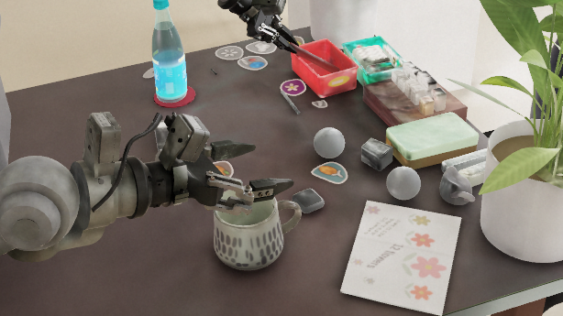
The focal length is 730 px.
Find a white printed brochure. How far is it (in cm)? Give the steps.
Position in the image: (397, 236)
Edges: (353, 247), (451, 266)
Size in pixels = sqrt((451 - 353)^2 + (266 - 247)^2) = 100 px
True size ≈ 14.6 cm
Distance = focal length * true size / size in pixels = 730 * 14.6 / 100 = 106.6 cm
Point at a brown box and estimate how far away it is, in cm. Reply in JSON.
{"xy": [385, 95], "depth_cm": 143.2}
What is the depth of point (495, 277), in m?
1.069
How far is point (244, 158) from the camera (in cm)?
136.5
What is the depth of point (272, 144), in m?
1.396
